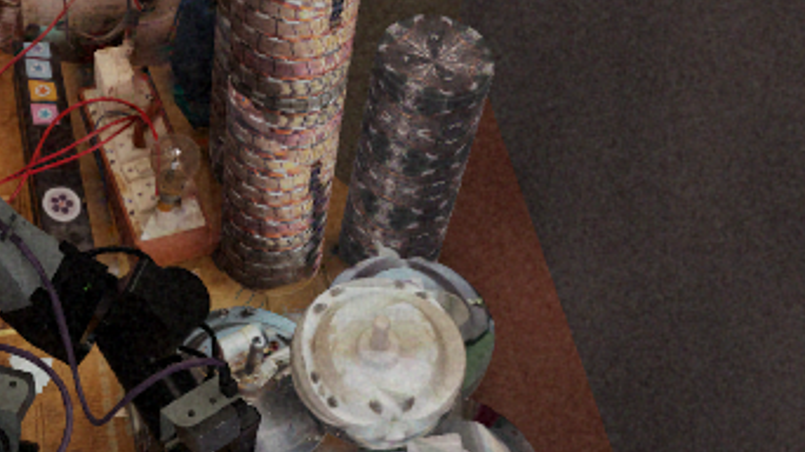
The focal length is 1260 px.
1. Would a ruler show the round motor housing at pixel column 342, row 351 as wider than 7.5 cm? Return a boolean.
True
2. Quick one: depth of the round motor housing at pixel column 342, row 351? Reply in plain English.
About 120.0 cm.
